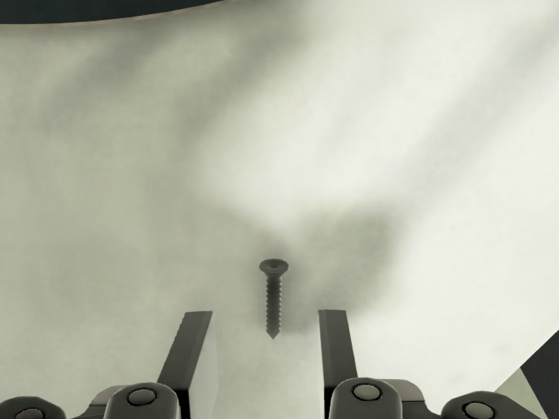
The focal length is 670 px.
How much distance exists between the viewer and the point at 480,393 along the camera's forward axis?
0.114m

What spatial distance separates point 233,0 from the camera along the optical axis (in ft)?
0.487

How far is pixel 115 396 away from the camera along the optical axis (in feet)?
0.380

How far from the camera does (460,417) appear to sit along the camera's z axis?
0.108m

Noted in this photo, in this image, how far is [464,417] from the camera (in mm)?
108

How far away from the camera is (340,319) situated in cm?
15.3

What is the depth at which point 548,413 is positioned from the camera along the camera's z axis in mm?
540

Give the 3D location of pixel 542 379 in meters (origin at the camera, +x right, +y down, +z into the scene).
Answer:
(0.227, 0.146, 0.570)

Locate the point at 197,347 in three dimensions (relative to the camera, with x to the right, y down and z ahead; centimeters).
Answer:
(-1.7, 2.9, 14.2)

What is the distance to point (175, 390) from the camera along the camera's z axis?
126 millimetres
